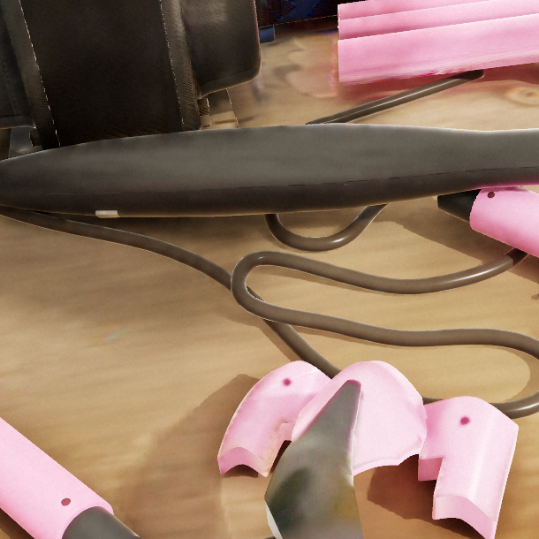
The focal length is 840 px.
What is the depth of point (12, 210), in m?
0.348
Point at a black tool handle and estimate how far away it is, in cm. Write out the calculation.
Position in the image: (390, 169)
Opposite edges: (245, 127), (249, 214)
Size in the image = √((249 − 245)² + (214 − 127)²) = 87 px
True size ≈ 3.1 cm
Depth = focal length × true size / size in the image = 840 × 3.1 / 87 = 29.9 cm
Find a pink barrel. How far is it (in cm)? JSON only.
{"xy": [1, 448], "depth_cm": 23.0}
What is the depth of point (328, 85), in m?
0.406
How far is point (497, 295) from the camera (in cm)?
28.1
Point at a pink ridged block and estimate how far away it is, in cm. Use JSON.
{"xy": [446, 40], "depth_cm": 37.3}
